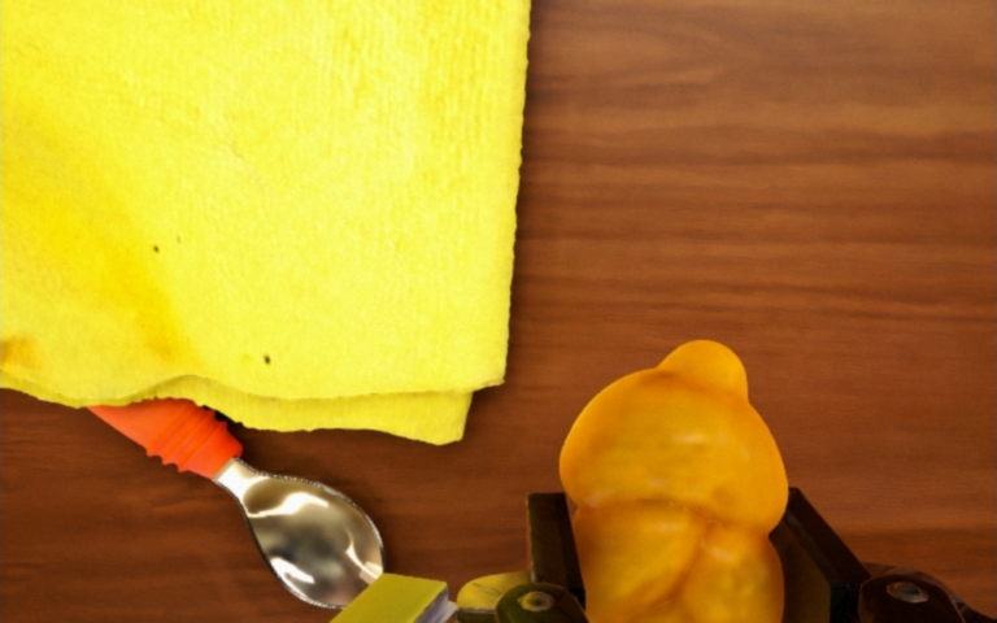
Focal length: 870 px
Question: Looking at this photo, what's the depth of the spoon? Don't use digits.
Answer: two hundred thirty-two millimetres

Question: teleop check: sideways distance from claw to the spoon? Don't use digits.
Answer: left: eighty-one millimetres

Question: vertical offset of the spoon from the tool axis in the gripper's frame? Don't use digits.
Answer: down: thirty-two millimetres

